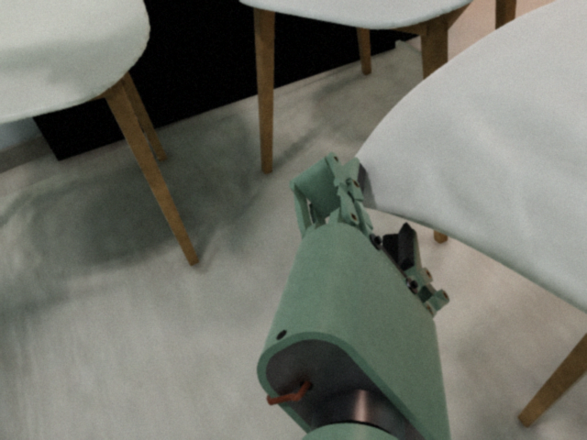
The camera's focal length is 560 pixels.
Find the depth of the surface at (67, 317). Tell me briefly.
Depth: 955 mm.
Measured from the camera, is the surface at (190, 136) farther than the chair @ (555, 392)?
Yep.
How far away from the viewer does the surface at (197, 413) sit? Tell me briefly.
Estimated at 799 mm.
